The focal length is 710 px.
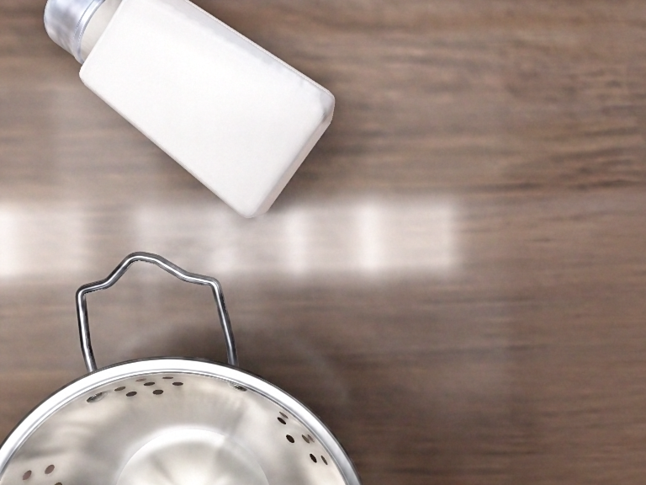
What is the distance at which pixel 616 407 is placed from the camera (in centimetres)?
20.7

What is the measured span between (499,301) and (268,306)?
6.7 cm

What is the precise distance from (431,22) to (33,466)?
0.525ft

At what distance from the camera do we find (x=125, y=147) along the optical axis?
0.202m

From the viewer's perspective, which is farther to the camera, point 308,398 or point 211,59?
point 308,398

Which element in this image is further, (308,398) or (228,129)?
(308,398)

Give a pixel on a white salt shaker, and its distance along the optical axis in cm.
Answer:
[211,109], 16.8 cm

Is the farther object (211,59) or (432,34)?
(432,34)

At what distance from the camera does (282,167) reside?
167 mm

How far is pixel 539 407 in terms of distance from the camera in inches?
8.14

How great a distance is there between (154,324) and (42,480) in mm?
50

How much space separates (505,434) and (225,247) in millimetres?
98

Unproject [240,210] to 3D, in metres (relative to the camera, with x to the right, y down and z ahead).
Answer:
(-0.019, -0.008, 0.168)

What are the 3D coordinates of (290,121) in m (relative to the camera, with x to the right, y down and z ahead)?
(-0.008, -0.028, 0.166)

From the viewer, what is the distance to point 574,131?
20.2 centimetres

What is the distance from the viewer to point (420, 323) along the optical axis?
0.205 m

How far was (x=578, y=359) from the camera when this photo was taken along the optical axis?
0.676ft

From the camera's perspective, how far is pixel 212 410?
0.195 m
